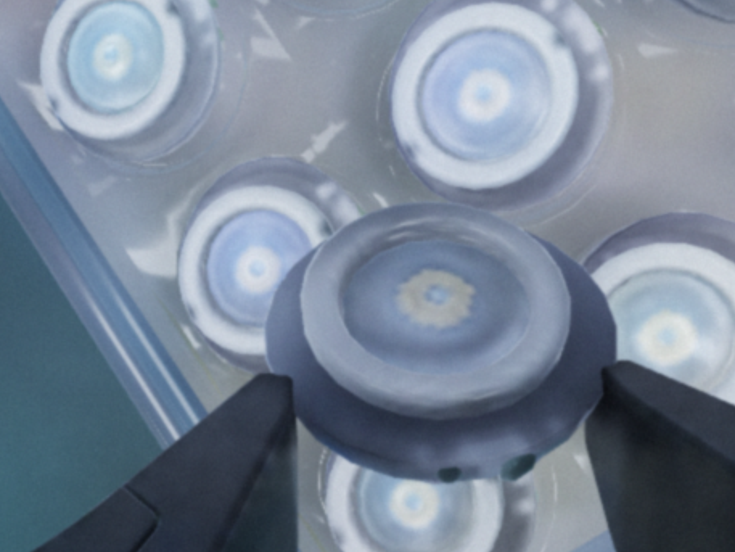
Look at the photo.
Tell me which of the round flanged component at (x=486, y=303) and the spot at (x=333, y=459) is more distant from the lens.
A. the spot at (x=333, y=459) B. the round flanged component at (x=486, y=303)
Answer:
A. the spot at (x=333, y=459)
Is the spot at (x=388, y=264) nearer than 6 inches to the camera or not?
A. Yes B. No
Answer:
A. Yes
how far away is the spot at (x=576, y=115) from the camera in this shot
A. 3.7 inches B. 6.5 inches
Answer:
B. 6.5 inches
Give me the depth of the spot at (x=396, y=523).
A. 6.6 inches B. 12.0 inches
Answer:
A. 6.6 inches
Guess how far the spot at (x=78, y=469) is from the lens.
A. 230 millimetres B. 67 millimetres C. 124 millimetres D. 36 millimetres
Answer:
A. 230 millimetres
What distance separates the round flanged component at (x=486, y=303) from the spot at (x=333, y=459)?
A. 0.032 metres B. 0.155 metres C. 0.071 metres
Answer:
C. 0.071 metres
